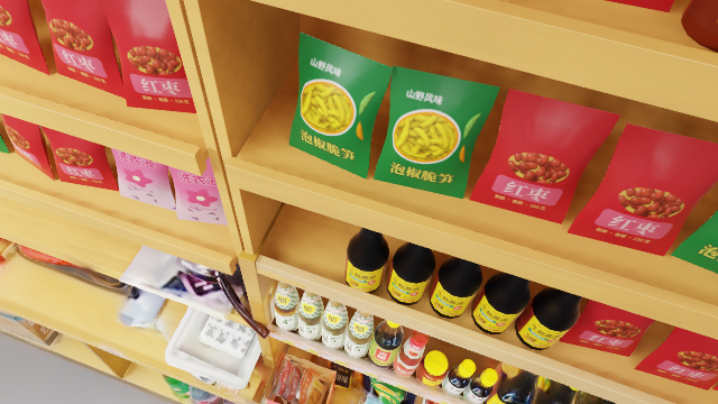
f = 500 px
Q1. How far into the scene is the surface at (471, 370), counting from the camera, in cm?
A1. 108.8 centimetres

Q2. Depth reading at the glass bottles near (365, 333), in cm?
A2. 109.3 centimetres

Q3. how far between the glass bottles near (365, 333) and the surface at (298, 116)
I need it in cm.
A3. 57.7 centimetres

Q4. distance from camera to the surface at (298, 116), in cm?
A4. 69.5 centimetres

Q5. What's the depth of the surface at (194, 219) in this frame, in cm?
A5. 103.1 centimetres

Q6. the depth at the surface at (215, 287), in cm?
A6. 127.6 centimetres

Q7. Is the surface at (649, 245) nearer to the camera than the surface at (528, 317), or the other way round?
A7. the surface at (649, 245)

